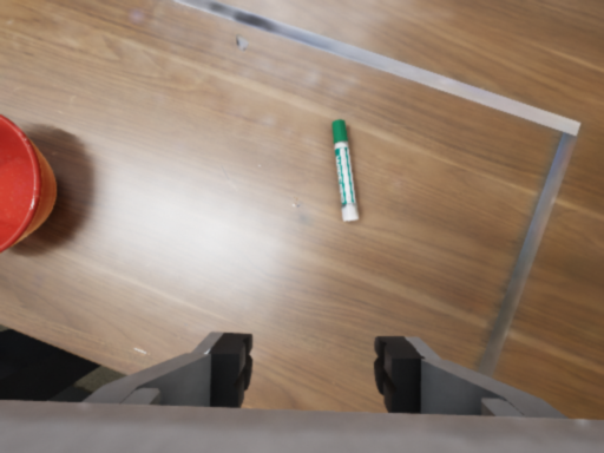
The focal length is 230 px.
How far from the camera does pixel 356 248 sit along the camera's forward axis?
0.940ft

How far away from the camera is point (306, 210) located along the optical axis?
288mm

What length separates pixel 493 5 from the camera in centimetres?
29.0

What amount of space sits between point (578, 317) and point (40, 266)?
2.188 feet

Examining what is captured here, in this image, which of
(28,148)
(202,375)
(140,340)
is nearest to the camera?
(202,375)

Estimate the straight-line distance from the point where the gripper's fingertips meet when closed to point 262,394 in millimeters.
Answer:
260

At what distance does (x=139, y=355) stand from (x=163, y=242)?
14.3 cm

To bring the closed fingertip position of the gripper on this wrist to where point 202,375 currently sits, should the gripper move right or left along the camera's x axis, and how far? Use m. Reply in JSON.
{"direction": "left", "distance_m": 0.032}

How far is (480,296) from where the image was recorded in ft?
0.93

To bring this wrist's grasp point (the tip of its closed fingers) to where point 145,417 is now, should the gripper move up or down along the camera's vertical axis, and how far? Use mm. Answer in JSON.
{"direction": "up", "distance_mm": 19}

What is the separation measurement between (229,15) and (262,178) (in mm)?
213

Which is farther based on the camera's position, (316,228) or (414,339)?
(316,228)

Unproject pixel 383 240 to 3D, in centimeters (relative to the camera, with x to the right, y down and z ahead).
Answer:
(10.1, 1.7, 28.6)

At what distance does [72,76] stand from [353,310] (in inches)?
18.25

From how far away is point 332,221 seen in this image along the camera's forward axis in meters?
0.29

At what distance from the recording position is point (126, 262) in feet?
0.95

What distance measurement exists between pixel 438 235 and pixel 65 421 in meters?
0.32

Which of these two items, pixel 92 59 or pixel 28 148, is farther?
pixel 92 59

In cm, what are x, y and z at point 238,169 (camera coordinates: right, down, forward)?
(-7.9, -7.2, 29.1)

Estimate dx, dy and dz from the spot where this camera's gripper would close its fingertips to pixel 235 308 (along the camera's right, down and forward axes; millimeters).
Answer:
(-87, 55, 201)

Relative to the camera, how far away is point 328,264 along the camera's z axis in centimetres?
28.7

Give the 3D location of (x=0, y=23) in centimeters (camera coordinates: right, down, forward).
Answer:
(-38.9, -26.3, 29.9)

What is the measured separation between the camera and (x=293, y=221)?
0.946 feet

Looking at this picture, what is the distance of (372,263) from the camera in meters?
0.29

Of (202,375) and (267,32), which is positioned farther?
(267,32)

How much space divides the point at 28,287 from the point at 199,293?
217 mm

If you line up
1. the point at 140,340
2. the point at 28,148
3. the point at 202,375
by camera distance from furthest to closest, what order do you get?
the point at 140,340
the point at 28,148
the point at 202,375
